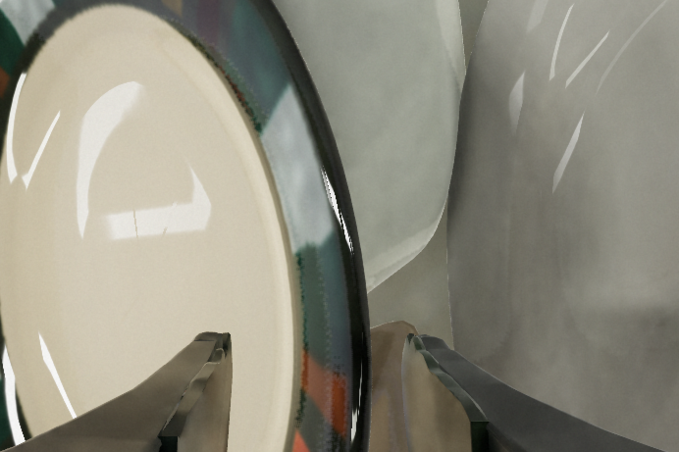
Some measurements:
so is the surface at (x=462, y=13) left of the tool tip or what no
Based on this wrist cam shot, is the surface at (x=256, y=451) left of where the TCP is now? yes
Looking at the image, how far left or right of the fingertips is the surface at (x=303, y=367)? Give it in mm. 3 millimetres left
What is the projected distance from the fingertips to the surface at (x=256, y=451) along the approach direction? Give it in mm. approx. 17 millimetres
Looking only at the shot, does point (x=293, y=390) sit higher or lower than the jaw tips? lower
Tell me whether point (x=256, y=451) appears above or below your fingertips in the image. below
